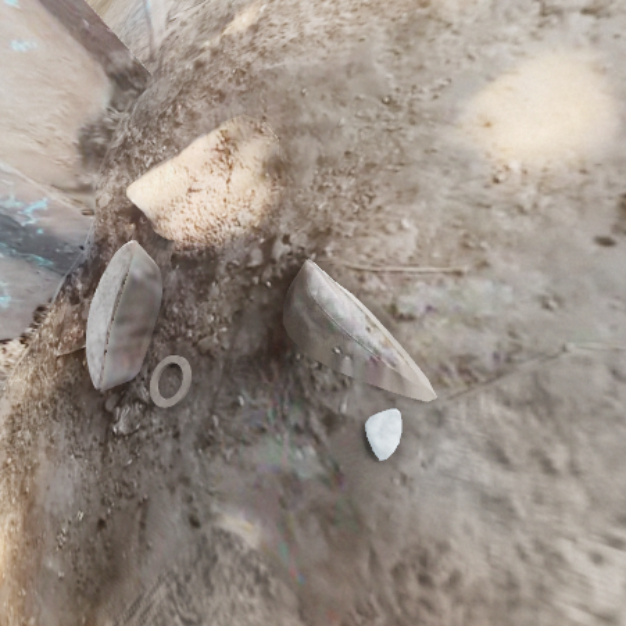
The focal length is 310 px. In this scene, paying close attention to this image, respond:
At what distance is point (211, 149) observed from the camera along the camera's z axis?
22.6 cm

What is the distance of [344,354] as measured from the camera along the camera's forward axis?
0.485ft

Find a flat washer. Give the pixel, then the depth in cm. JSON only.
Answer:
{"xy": [185, 386], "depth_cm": 17.9}

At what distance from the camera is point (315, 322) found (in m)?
0.15

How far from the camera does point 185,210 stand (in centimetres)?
22.2

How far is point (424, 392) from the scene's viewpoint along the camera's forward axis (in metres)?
0.14

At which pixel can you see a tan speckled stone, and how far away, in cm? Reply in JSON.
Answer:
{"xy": [220, 158], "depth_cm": 22.4}

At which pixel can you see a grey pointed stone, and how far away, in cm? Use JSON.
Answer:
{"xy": [135, 317], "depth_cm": 19.1}

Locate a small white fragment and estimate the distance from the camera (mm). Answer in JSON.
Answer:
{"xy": [378, 430], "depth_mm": 133}

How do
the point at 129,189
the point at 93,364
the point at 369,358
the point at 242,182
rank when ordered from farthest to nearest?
the point at 129,189, the point at 242,182, the point at 93,364, the point at 369,358

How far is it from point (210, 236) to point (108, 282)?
75 mm

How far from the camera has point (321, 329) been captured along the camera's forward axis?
0.15 m

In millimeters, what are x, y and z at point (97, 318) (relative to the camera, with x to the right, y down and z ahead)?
(-138, 3, 179)

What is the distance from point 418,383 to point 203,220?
0.585ft

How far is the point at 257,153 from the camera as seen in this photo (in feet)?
0.72

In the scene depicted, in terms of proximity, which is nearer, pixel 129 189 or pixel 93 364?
pixel 93 364

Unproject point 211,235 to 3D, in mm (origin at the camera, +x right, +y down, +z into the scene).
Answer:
(-75, -57, 215)

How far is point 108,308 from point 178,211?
91 millimetres

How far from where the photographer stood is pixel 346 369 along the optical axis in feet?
0.49

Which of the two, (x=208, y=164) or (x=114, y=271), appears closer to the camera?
(x=114, y=271)

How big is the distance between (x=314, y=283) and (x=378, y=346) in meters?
0.04
